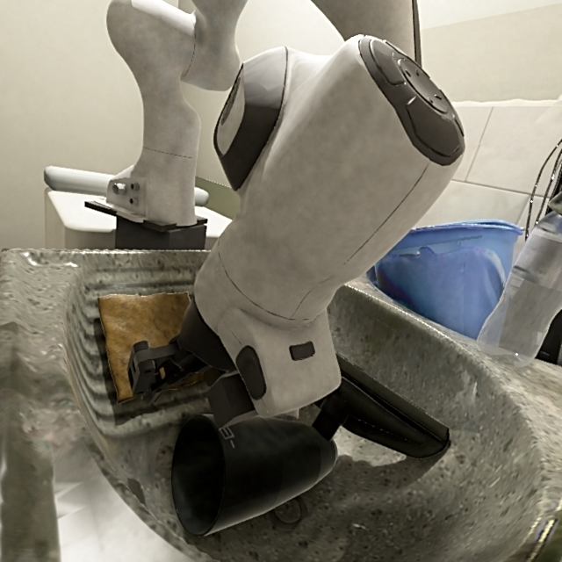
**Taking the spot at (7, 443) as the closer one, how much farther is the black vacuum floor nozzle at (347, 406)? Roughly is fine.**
26 cm.

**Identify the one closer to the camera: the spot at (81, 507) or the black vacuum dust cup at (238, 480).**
The spot at (81, 507).

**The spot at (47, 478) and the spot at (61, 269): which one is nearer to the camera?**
The spot at (47, 478).

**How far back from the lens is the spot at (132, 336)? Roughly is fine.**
39 cm.

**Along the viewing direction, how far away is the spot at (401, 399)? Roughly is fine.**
42 cm.

